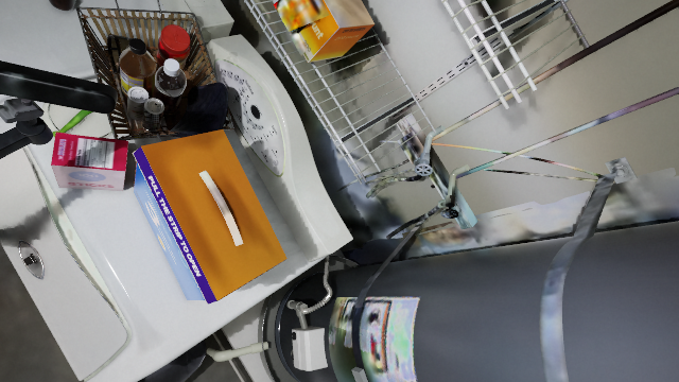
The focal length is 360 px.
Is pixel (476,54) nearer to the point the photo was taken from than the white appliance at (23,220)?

yes

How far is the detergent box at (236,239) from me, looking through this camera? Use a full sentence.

The depth at the detergent box at (236,239) is 63 centimeters.

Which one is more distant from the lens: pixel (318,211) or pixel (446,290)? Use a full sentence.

Ranking pixel (318,211) and pixel (446,290) by depth, the farther comes out as pixel (318,211).

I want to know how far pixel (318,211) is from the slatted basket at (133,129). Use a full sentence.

The straight-line distance between pixel (318,211) and the slatted basket at (133,129) is 50 centimeters.

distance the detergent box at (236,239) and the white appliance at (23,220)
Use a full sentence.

From the detergent box at (236,239) to the white appliance at (23,220) it is 51 centimeters.

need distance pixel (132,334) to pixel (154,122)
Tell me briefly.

Straight-line distance, pixel (132,334) to pixel (154,122): 48 centimeters.

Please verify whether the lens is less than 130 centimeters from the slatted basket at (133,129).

yes

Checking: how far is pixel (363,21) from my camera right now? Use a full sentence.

The camera sees pixel (363,21) at a depth of 73 centimeters.

